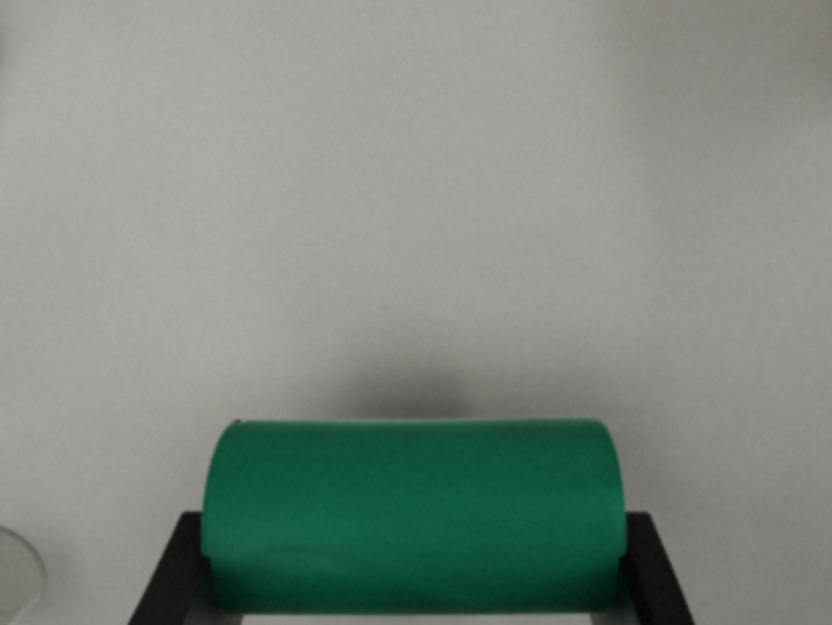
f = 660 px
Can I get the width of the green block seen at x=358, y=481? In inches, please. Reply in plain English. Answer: The span of the green block seen at x=358, y=481 from edge to edge is 1.1 inches.
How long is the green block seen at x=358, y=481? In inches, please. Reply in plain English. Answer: The estimate for the length of the green block seen at x=358, y=481 is 2.3 inches.
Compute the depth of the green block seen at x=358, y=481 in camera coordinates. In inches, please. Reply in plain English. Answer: The distance from the camera to the green block seen at x=358, y=481 comes out to 3.7 inches.
